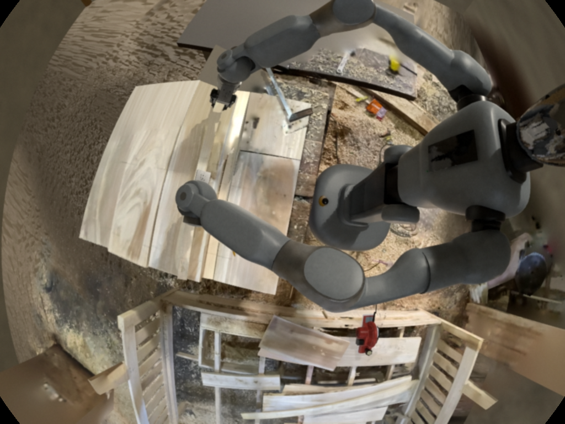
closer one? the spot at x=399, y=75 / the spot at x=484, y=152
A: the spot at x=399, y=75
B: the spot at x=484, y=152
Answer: B
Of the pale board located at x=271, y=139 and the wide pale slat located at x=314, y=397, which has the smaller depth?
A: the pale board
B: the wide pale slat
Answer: A
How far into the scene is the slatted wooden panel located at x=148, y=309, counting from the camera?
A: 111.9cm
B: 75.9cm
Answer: A
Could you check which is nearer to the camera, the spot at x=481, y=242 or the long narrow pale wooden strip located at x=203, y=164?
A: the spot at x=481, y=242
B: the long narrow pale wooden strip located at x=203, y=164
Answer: A
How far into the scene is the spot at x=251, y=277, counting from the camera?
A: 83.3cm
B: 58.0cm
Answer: A
